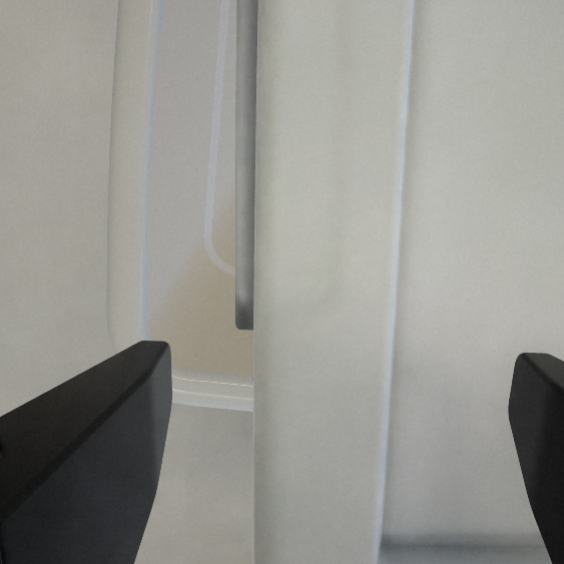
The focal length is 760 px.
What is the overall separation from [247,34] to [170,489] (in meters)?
0.192

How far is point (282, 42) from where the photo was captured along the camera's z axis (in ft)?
0.397

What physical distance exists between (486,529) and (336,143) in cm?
8.2

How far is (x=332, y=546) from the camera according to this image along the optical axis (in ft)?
0.469

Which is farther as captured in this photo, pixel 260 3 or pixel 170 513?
pixel 170 513

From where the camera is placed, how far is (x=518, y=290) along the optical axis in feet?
0.449

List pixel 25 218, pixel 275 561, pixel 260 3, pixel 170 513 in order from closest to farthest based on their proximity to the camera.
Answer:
pixel 260 3
pixel 275 561
pixel 25 218
pixel 170 513

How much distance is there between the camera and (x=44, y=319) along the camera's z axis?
263mm

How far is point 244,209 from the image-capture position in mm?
139

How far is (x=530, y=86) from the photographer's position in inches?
5.05

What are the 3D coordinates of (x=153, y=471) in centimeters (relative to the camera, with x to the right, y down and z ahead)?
(-1.6, 2.4, 9.7)

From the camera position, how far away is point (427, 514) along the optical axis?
148 millimetres

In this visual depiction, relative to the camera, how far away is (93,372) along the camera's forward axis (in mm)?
91

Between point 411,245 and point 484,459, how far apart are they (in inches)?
1.76

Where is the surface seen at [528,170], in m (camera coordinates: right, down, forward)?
(0.043, -0.019, 0.132)

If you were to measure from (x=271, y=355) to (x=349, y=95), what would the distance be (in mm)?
46

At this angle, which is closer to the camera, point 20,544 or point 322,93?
point 20,544

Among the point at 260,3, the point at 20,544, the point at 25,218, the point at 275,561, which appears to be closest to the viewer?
the point at 20,544

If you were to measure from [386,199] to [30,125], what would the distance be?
6.29 inches

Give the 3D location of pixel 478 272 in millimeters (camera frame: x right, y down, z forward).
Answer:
(35, -2, 136)

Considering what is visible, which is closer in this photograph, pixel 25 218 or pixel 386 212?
pixel 386 212

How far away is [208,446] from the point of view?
0.901 ft
